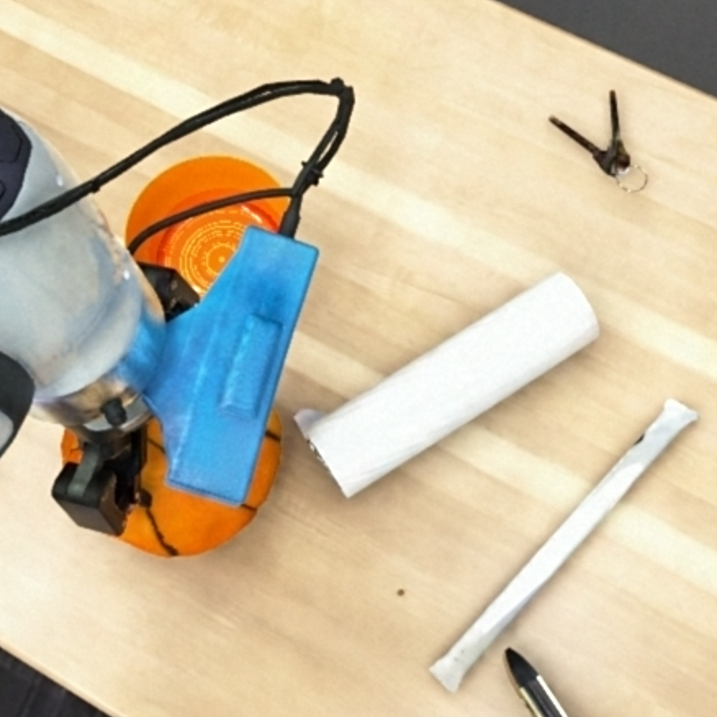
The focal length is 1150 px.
Need depth of the long white stick at (637, 459) from the camera. Use millimeters. Answer in a sentence. The long white stick at (637, 459) is at a depth of 757 mm.
So how far away from us is the white roll at (378, 411) in this picture, in millimeters? Answer in a sentence. From where the picture was taken, the white roll at (378, 411) is about 741 mm away.
Who's farther from the camera here, the spot at pixel (35, 714) or the spot at pixel (367, 5)? Answer in a sentence. Comparing how far the spot at pixel (35, 714) and the spot at pixel (367, 5) are from the camera, the farther is the spot at pixel (35, 714).
please estimate depth for the spot at pixel (43, 33)
Use millimeters. Answer in a sentence. The camera sees the spot at pixel (43, 33) at a depth of 924 mm.
How far from the camera would you say the spot at pixel (5, 89) is, in millimeters? Answer in a sentence. In camera coordinates, the spot at pixel (5, 89) has a depth of 909 mm.
